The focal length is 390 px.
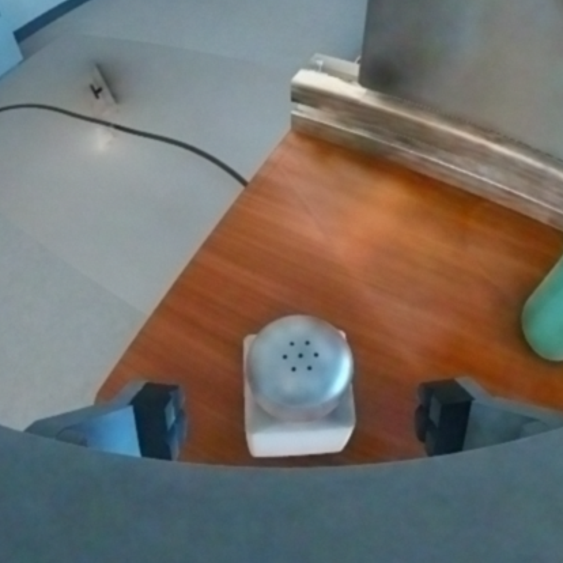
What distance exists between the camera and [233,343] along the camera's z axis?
167mm

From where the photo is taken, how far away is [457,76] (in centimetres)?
15.8

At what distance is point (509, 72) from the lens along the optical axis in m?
0.142

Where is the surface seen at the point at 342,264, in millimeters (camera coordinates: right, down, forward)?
(29, -8, 186)

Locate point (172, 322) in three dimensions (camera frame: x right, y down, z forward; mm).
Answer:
(-50, 20, 172)

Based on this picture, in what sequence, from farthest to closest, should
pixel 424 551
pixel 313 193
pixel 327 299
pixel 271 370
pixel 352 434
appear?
1. pixel 313 193
2. pixel 327 299
3. pixel 352 434
4. pixel 271 370
5. pixel 424 551

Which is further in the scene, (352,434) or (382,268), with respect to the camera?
(382,268)

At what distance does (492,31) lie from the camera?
0.130m

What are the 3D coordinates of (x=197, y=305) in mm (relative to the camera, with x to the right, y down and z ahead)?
(-38, 11, 176)

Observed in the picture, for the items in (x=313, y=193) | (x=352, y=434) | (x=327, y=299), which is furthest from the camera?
(x=313, y=193)

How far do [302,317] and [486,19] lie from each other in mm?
154

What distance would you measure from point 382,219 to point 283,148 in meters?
0.076

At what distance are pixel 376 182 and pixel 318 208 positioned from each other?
3.9 cm

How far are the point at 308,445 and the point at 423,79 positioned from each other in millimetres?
175

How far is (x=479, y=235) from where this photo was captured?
193mm

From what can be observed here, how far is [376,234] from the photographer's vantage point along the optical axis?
194 mm

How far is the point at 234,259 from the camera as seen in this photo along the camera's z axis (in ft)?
0.617

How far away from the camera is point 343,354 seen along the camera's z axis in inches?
3.41

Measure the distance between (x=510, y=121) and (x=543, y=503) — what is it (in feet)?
0.616

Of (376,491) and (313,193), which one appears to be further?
(313,193)

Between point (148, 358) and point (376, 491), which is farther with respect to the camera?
point (148, 358)

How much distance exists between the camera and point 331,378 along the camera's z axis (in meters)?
0.083

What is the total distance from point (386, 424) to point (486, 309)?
2.96 inches
